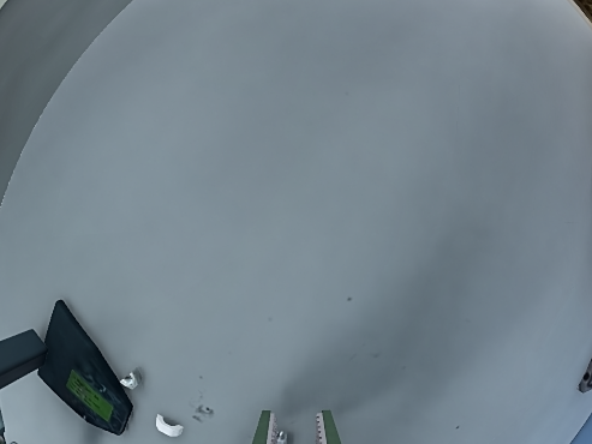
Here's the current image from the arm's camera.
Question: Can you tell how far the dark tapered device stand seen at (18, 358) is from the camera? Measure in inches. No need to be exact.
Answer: around 4 inches

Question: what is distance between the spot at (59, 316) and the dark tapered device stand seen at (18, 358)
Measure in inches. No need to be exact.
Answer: around 2 inches

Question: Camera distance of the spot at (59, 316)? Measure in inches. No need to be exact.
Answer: around 5 inches

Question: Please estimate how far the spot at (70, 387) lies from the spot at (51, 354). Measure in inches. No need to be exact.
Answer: around 1 inch

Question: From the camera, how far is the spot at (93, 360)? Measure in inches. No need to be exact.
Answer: around 5 inches

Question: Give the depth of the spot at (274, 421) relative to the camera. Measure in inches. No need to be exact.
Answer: around 4 inches

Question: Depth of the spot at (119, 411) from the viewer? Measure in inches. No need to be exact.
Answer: around 5 inches

